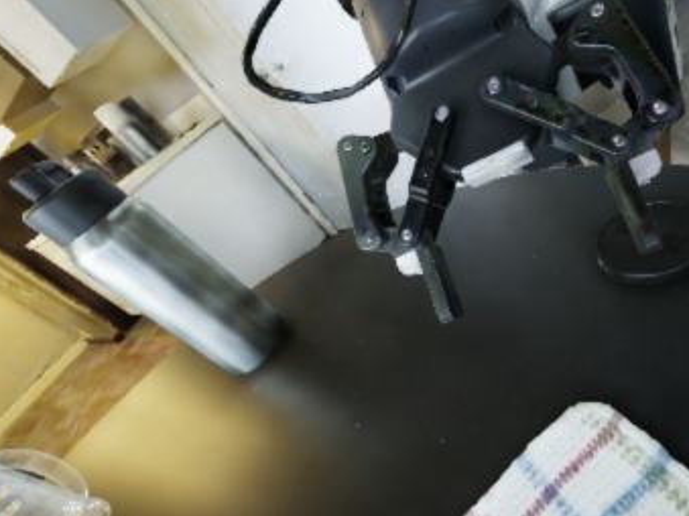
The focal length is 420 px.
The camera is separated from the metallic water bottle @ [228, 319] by 49 cm.
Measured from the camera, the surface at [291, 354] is 49 cm away.
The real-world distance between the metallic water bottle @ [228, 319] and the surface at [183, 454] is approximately 15 cm.
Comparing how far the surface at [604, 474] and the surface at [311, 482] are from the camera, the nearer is the surface at [604, 474].
